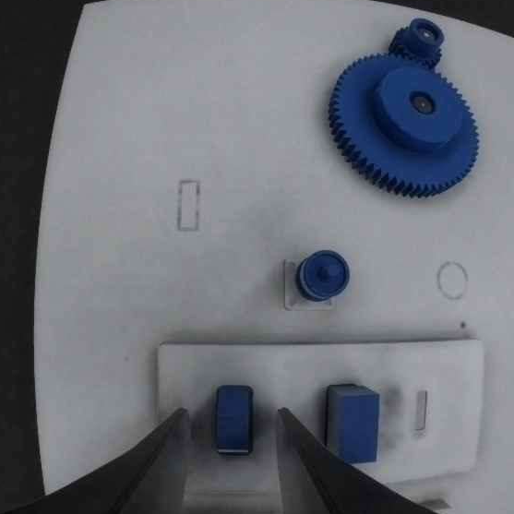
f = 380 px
Is the robot's tool lined up with the blue stepped cylinder near x=311, y=275, allowing 2.3 cm of error? (yes/no)
no

How far ahead of your fingertips is the blue stepped cylinder near x=311, y=275, counting only the way the gripper faces?
2.2 cm along the approach axis.

Still short of the large blue gear near x=446, y=135 after the jaws advance 3.6 cm straight ahead? (yes/no)
yes

Approach-axis distance from fingertips to the point at x=399, y=281, please.
Approximately 4.1 cm.

How big is the sideways gap from the hand to the large blue gear near x=446, y=135, and which way?
Best guess: 7.5 cm right.

Compared with the jaws, is the point at x=399, y=281 on the left or the right?
I'm going with right.

